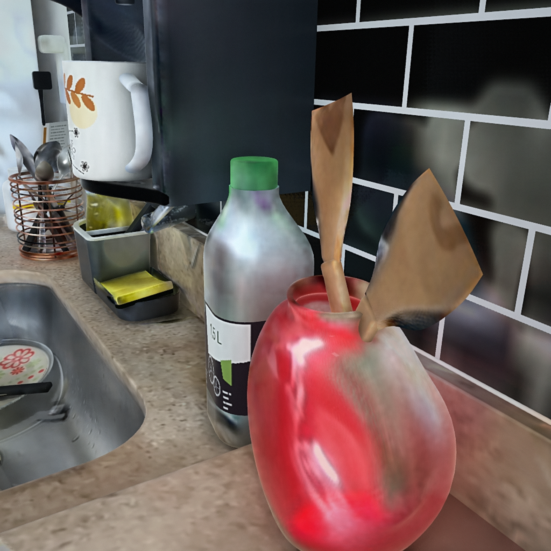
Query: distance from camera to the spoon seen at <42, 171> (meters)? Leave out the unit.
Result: 0.864
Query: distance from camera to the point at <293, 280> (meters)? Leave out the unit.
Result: 0.436
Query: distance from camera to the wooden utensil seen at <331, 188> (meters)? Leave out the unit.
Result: 0.372
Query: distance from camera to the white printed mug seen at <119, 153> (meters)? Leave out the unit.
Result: 0.472
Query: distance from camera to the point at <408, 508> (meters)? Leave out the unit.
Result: 0.298
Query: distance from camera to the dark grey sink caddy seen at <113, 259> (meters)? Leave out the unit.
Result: 0.781
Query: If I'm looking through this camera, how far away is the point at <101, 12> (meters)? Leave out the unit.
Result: 0.523
